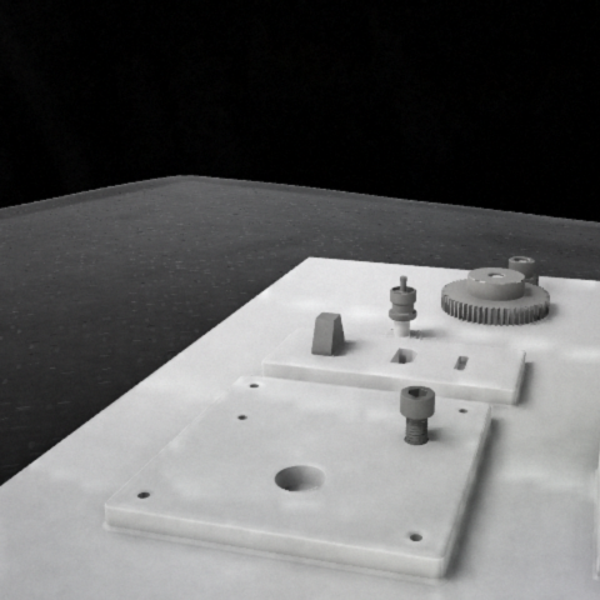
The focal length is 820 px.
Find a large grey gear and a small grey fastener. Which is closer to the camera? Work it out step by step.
Large grey gear: at (500, 296), depth ≈ 46.3 cm
Small grey fastener: at (414, 406), depth ≈ 29.6 cm
Compare the depths: 29.6 < 46.3
Closer to the camera: small grey fastener
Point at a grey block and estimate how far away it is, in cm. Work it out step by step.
Position in the image: (334, 331)
Endpoints: (326, 356), (332, 312)
Span in pixels = sqrt((332 - 326)^2 + (356 - 312)^2) = 44 px
Physical span ≈ 2.1 cm
Depth = focal length * physical span / span in pixels = 820 * 2.1 / 44 = 39.1 cm
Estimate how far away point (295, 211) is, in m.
0.760
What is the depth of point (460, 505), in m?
0.265
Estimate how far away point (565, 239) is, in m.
0.673
